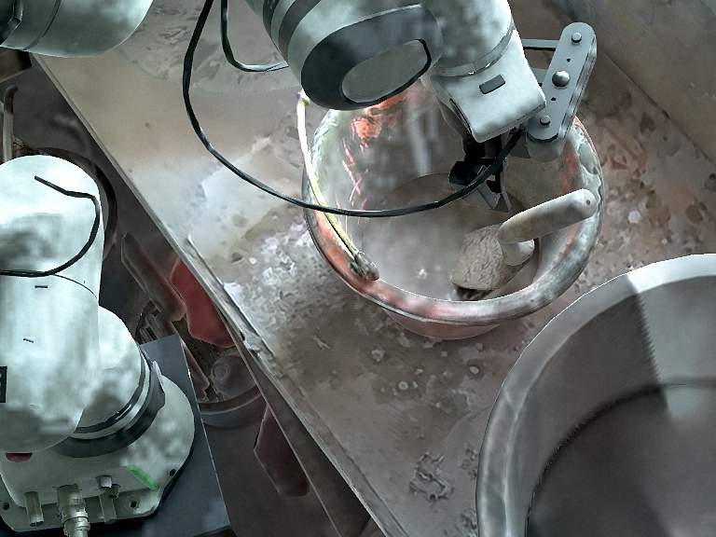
Which of the two, the trowel seen at (503, 249) or the surface at (80, 333), is further from the camera?
A: the trowel seen at (503, 249)
B: the surface at (80, 333)
A

how far apart the trowel seen at (503, 249) and the surface at (491, 64)
1 foot.

Estimate depth: the surface at (47, 496).
A: 4 feet
B: 2 feet
A

Compare the surface at (15, 164) with the surface at (656, 508): which one is closer to the camera?
A: the surface at (15, 164)
B: the surface at (656, 508)
A

What's the range from the camera to the surface at (439, 323)?
A: 4 feet
B: 2 feet
C: 1 foot
A

